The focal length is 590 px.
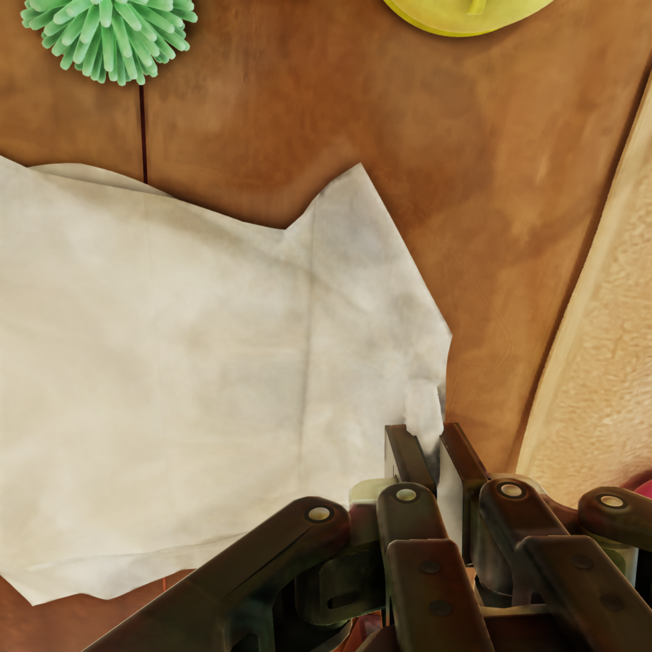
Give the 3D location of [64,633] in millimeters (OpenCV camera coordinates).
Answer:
(-119, 140, 269)

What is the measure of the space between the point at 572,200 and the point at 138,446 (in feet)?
0.553

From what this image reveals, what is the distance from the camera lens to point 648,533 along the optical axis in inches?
4.23

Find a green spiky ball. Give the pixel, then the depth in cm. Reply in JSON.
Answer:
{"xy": [94, 51], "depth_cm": 13.2}

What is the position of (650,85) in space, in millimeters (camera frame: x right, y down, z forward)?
(92, -68, 168)

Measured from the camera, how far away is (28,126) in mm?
163

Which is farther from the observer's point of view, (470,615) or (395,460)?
(395,460)

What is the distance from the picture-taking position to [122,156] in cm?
16.9

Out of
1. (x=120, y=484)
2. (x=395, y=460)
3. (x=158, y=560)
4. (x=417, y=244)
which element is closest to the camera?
(x=395, y=460)

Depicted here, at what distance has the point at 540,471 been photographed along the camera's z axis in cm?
23.1

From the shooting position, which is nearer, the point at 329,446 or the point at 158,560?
the point at 329,446

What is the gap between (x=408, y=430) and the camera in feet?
0.520

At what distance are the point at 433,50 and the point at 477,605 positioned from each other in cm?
13.9

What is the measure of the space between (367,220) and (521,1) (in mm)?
61

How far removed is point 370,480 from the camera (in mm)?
139

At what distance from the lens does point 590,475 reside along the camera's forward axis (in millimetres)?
229

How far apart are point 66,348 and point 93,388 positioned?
17 mm

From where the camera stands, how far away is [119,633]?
0.085m
